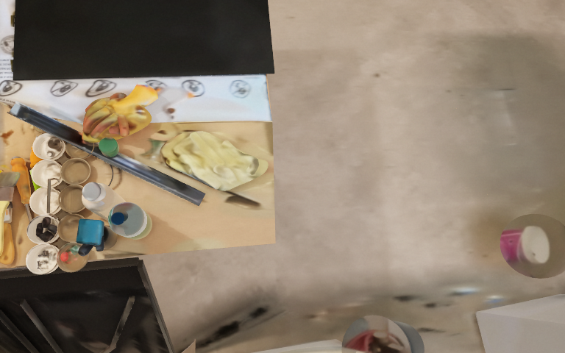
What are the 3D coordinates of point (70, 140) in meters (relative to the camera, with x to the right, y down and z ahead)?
(-0.563, -0.095, 1.018)

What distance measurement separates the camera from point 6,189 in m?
0.969

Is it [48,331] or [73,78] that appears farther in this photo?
[48,331]

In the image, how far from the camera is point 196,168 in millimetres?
1054

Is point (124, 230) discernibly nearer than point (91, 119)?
Yes

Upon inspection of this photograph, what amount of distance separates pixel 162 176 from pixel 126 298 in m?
0.545

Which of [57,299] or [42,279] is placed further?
[57,299]

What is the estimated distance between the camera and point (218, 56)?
1.197 meters

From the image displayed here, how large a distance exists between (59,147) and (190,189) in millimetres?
363

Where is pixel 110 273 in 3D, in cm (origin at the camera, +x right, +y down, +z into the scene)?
(-53.5, 30.1, 119.3)

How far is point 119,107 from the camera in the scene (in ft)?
3.379

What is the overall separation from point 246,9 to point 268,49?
0.524ft

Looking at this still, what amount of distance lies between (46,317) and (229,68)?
1056 mm

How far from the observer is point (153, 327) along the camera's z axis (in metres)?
1.527

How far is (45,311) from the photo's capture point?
4.252ft

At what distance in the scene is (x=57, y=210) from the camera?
984 millimetres

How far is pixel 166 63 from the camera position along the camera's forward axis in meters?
1.161
